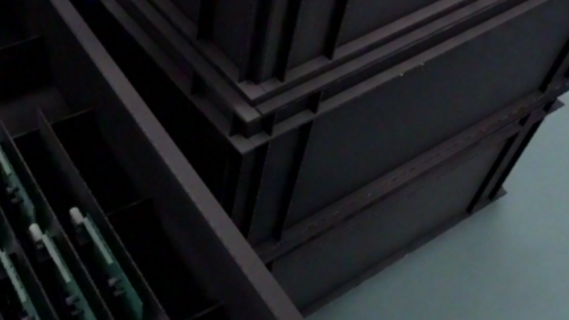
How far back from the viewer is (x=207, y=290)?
0.66 metres

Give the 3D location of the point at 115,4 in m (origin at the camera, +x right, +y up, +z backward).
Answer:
(-0.184, 0.170, -0.813)

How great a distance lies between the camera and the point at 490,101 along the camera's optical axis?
107.2cm

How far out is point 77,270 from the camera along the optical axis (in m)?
0.62

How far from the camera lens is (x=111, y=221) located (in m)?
0.68

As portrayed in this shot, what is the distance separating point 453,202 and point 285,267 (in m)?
0.40

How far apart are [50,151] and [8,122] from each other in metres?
0.12

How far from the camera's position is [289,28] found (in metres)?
0.63

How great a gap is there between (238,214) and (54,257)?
0.856ft

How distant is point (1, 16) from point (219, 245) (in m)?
0.49

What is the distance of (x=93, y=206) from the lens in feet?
2.13

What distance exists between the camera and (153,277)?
2.304ft

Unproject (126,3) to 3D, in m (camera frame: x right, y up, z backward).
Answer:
(-0.169, 0.168, -0.799)

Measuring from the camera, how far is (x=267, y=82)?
2.194ft

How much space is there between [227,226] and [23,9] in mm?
417

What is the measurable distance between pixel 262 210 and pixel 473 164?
1.594ft

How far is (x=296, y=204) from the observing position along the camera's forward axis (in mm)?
898

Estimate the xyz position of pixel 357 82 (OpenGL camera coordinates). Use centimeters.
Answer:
(6.9, 7.7, -78.4)
